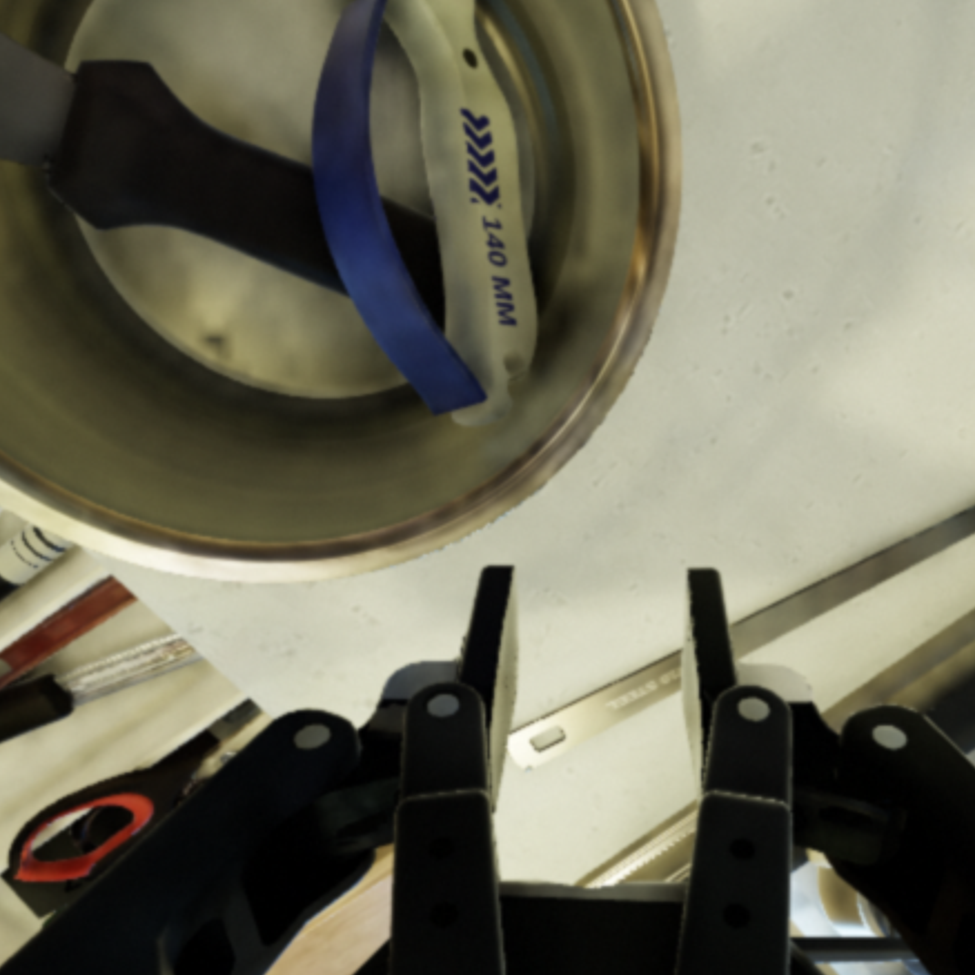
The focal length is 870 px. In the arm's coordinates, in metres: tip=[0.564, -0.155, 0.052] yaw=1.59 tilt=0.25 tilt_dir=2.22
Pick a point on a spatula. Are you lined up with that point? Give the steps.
Spatula: at (230, 185)
Where the gripper would land: (525, 418)
Offset right in the picture ≈ -0.073 m
Offset up in the picture ≈ 0.077 m
Picture right, in the arm's axes = (cos(yaw), sin(yaw)) = (cos(1.59), sin(1.59)) = (-0.019, 1.000)
Picture up, in the arm's axes = (-sin(yaw), cos(yaw)) = (-1.000, -0.019)
Move = offset right × picture right + offset up × picture up = -0.073 × (-0.019, 1.000) + 0.077 × (-1.000, -0.019) = (-0.076, -0.074) m
Target = tip + move = (0.564, -0.155) + (-0.076, -0.074) = (0.488, -0.229) m
Distance to move = √((-0.076)² + (-0.074)²) = 0.106 m
Lined up (within 0.02 m)? 0.106 ≥ 0.02, so no
